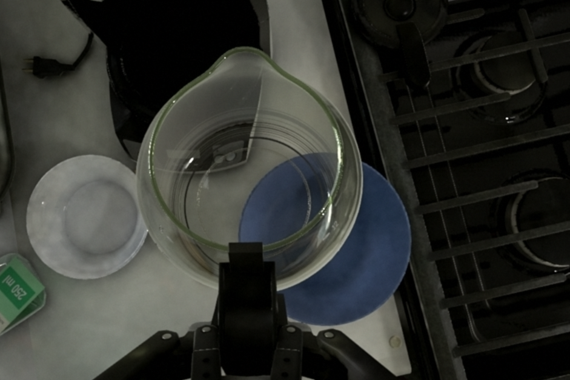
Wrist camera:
* **the round lid forward distance from tips along the gripper's pointing direction:** 0.216 m.
* **the round lid L/R of the gripper:** Right.
* **Up or down in image to aim the jaws at the power cord:** Up.
* **forward reach from the gripper tips to the white dish @ (82, 222):** 0.189 m.
* **TCP to the power cord along tool axis:** 0.232 m.
